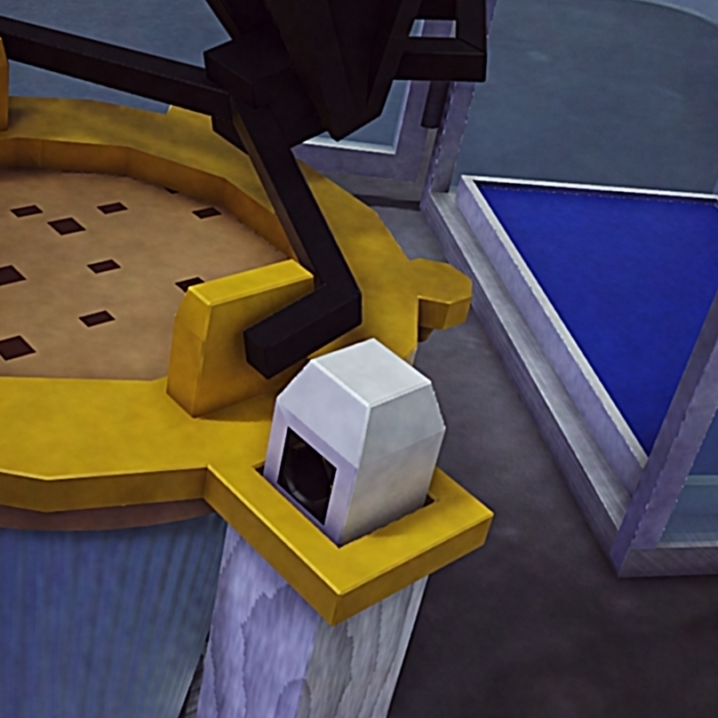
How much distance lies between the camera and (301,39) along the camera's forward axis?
18.3 cm

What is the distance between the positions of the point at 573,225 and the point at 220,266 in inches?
11.91

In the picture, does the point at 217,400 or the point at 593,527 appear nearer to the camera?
the point at 217,400

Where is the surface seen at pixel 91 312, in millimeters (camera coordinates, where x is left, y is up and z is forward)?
(43, 8, 190)

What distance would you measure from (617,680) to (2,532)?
18.8 centimetres

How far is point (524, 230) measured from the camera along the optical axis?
1.557 ft

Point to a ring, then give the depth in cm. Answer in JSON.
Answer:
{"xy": [37, 441], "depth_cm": 15.3}

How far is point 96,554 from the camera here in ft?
0.61

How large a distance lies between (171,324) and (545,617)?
175 millimetres

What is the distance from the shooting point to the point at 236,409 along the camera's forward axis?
16.6cm

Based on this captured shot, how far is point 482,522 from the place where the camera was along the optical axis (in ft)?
0.51

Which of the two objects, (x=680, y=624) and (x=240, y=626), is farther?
(x=680, y=624)

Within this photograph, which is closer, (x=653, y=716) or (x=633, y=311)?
(x=653, y=716)

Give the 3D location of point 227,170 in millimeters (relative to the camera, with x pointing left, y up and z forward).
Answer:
(25, 36, 228)

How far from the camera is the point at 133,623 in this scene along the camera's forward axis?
0.665 ft

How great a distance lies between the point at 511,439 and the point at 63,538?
0.756 ft

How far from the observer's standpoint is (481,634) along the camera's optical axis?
0.32 m

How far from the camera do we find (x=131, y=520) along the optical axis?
0.523ft
